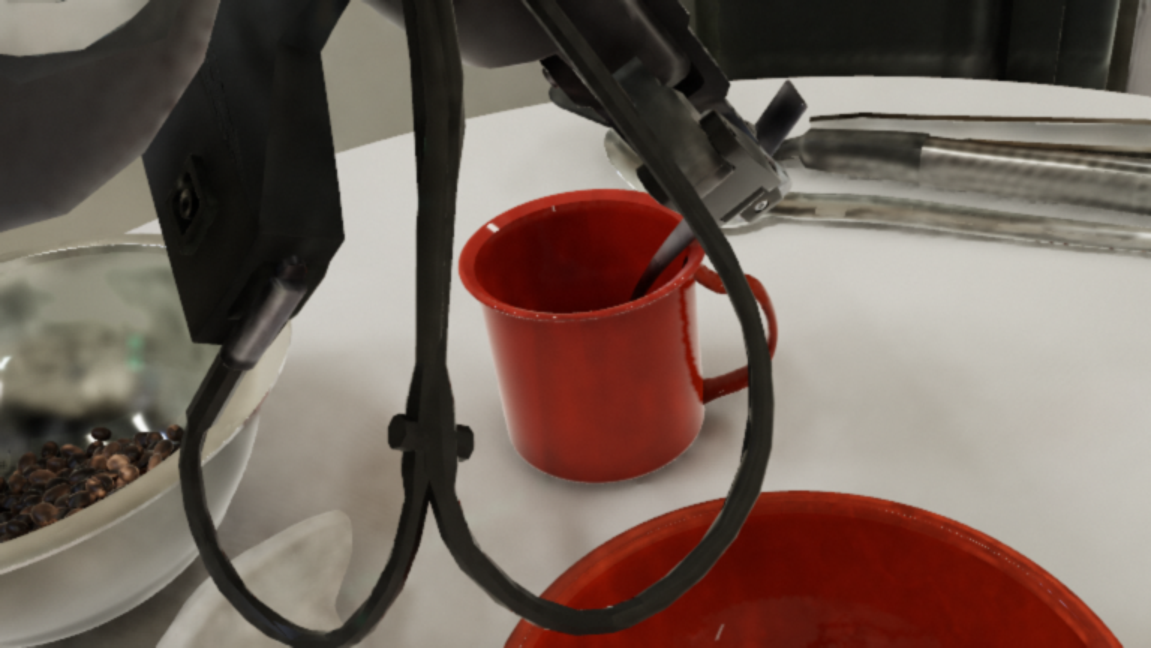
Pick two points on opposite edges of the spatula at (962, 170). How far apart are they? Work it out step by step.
True size ≈ 2.5 cm
Opposite edges: (960, 190), (967, 139)
Size in pixels = sqrt((967 - 960)^2 + (190 - 139)^2) = 51 px
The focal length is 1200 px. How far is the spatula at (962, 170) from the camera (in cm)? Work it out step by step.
Depth = focal length * true size / size in pixels = 1200 * 2.5 / 51 = 58.8 cm
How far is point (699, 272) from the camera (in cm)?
43.5
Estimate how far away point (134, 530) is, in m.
0.37
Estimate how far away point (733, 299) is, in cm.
26.1
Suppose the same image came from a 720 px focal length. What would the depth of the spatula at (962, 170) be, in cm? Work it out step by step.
Depth = focal length * true size / size in pixels = 720 * 2.5 / 51 = 35.3 cm
